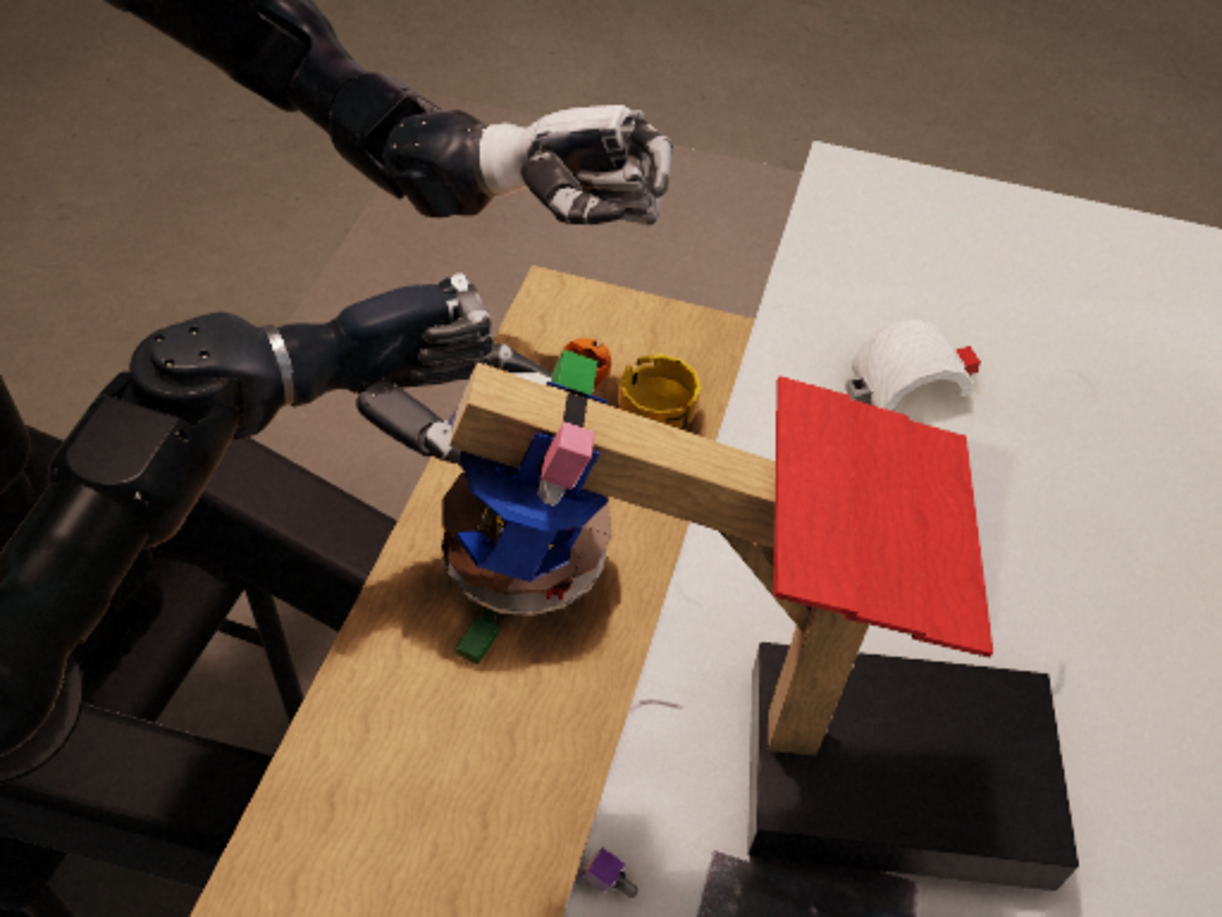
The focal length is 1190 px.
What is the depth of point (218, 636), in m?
1.674
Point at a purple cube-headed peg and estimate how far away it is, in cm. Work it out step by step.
Position in the image: (600, 868)
Edge pixels: (590, 859), (637, 895)
Span in pixels = √((637 − 590)² + (895 − 859)²) = 59 px
Physical span ≈ 3.6 cm
Distance from the camera = focal length × physical span / span in pixels = 1190 × 3.6 / 59 = 72.6 cm
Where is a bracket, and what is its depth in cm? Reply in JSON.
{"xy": [526, 531], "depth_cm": 55.6}
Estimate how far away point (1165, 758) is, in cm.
79.0
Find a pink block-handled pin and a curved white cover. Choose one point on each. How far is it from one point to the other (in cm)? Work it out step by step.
Pink block-handled pin: pixel (574, 462), depth ≈ 51.0 cm
Curved white cover: pixel (917, 361), depth ≈ 95.0 cm
Offset in the image plane ≈ 27.2 cm
Depth offset = 95.0 − 51.0 = 44.0 cm
Total distance = √(offset in the image plane² + depth offset²) = √(27.2² + 44.0²) = 51.7 cm
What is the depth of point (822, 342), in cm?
102.6
